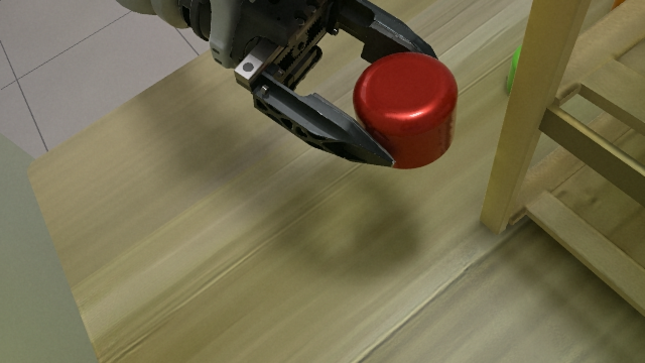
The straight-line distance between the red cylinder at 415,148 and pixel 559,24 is 8.0 centimetres.
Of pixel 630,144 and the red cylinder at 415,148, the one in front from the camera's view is the red cylinder at 415,148.
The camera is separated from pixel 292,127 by 23.6 centimetres.
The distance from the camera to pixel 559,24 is 18.1 centimetres.
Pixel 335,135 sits 22.5 centimetres from the camera.
